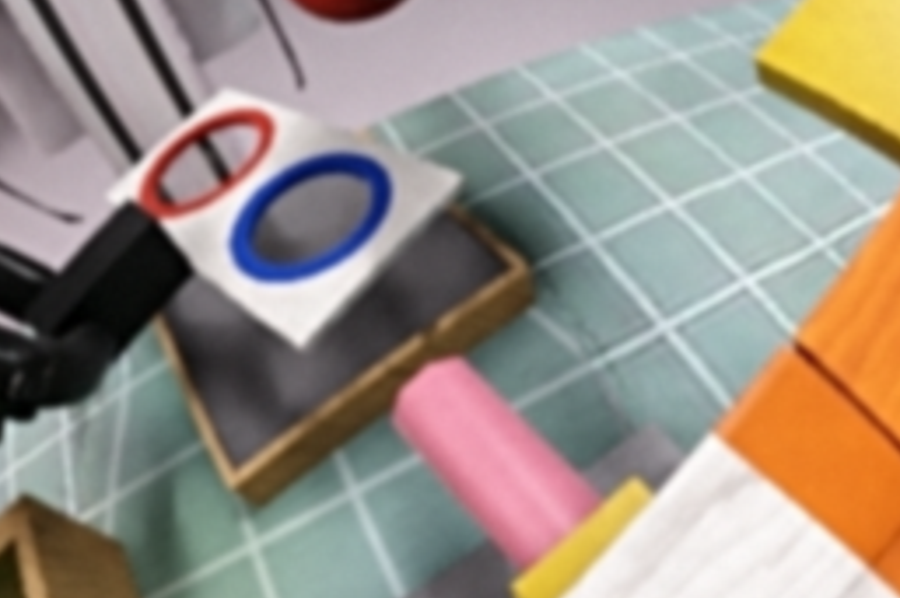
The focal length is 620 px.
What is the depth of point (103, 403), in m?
0.220
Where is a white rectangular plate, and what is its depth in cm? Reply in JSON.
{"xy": [320, 292], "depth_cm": 14.7}
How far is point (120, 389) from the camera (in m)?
0.222
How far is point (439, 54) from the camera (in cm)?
160.9
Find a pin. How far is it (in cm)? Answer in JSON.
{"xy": [537, 519], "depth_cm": 10.8}
